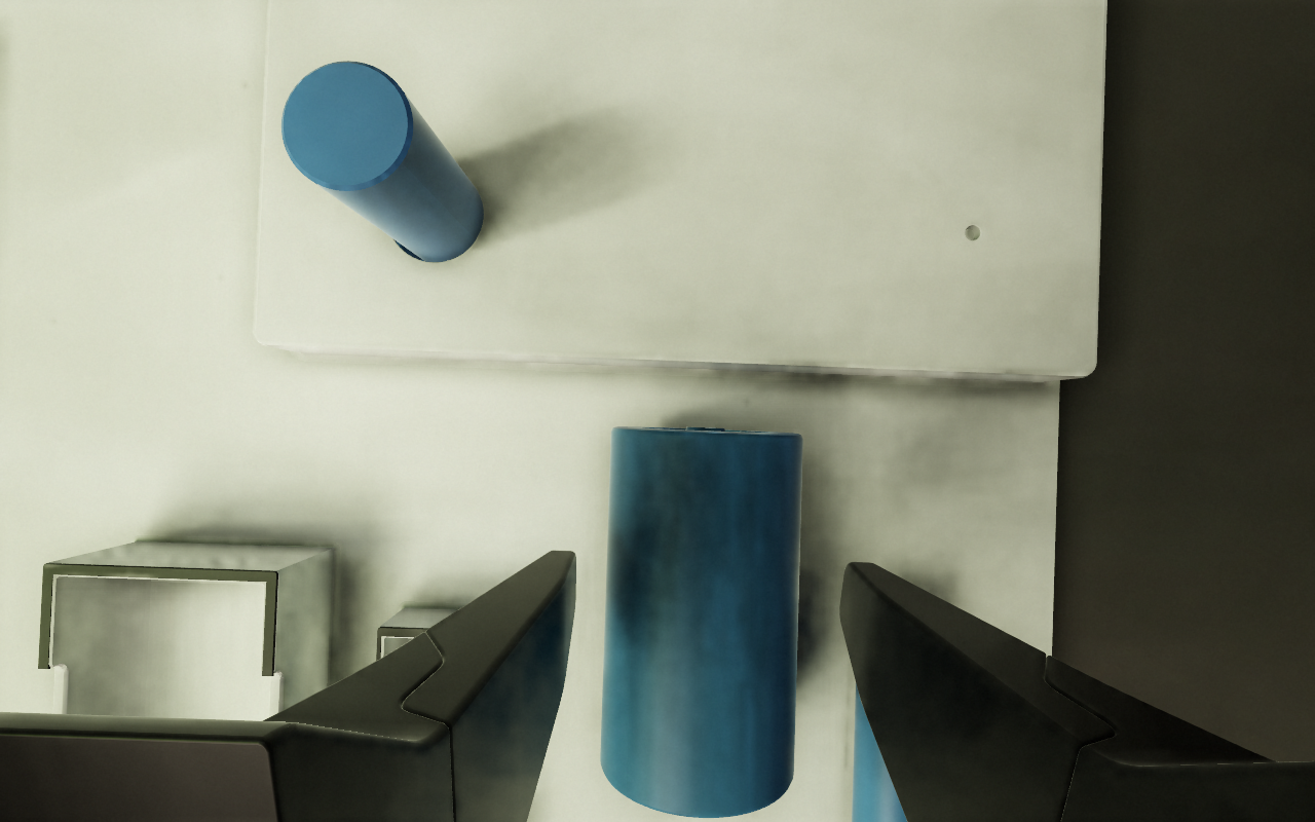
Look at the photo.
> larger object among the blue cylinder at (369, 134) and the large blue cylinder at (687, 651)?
The large blue cylinder
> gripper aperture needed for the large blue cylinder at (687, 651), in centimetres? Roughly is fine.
About 3 cm
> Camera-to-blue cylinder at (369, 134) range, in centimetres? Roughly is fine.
About 8 cm
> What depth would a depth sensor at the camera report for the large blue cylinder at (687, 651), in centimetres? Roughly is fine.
About 10 cm
